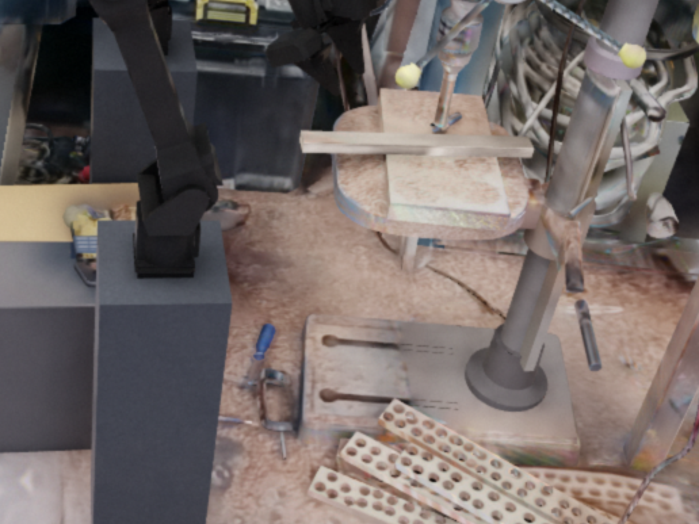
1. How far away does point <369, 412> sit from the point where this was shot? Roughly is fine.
6 ft.
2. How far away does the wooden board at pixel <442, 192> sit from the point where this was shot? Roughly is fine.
5 ft.
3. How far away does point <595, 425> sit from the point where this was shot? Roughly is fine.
6 ft.
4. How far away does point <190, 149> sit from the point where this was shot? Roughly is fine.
4 ft.
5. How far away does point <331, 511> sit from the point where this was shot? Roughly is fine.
5 ft.
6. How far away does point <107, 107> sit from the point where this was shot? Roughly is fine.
5 ft.
